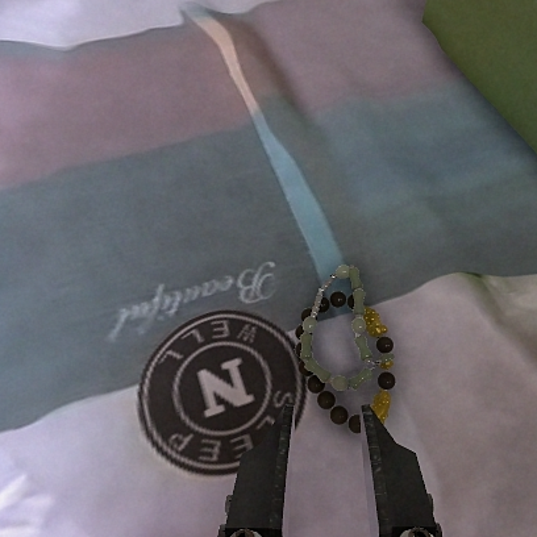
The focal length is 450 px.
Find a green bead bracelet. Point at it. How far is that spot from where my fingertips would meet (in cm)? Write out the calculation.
Where the fingertips would meet: pixel (327, 411), depth ≈ 17.0 cm
Green bead bracelet: pixel (362, 345), depth ≈ 22.9 cm
Forward = object depth − fingertip depth = 22.9 − 17.0 = 5.9 cm
Right of the fingertips ≈ 1.9 cm
Down from the fingertips ≈ -1.7 cm
Distance = √(forward² + right² + down²) = √(5.9² + 1.9² + (-1.7)²) = 6.4 cm
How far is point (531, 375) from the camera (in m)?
0.22
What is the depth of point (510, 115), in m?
0.31
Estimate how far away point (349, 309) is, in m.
0.25
